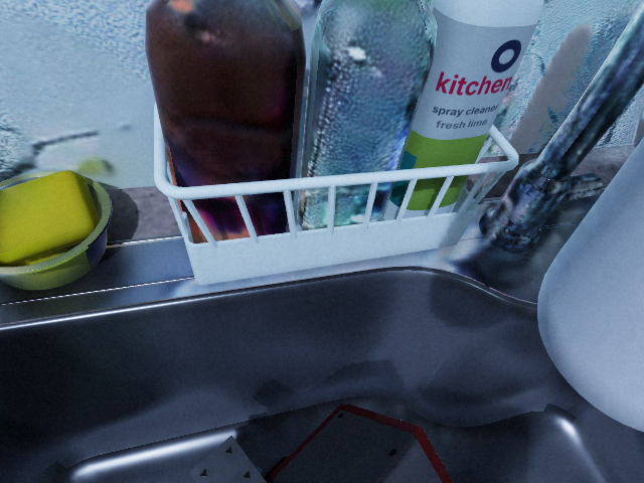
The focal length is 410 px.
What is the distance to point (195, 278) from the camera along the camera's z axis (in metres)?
0.27

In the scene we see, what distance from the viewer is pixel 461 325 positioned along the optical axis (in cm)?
33.6

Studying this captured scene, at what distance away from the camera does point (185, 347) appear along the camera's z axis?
0.31 meters

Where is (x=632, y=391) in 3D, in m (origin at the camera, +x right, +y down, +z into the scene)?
(0.072, 0.035, 0.095)

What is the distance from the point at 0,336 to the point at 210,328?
0.398 ft

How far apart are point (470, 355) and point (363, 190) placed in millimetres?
185

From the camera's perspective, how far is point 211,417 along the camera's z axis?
1.323 ft

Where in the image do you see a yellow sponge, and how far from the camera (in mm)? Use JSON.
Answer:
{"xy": [56, 211], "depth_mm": 258}

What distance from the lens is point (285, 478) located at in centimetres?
22.7

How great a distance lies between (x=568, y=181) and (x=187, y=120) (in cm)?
24.8

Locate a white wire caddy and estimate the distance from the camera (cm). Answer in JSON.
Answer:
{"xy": [333, 248], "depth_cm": 28.4}

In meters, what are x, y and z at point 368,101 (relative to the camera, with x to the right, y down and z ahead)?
(0.025, -0.075, 0.221)

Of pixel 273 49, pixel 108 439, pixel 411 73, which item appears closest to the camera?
pixel 273 49

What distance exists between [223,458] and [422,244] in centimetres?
19.4

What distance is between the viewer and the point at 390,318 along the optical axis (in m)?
0.35

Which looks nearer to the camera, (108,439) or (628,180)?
(628,180)

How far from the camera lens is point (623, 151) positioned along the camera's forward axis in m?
0.45

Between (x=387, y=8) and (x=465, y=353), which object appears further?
(x=465, y=353)

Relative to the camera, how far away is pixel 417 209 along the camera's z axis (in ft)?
1.00
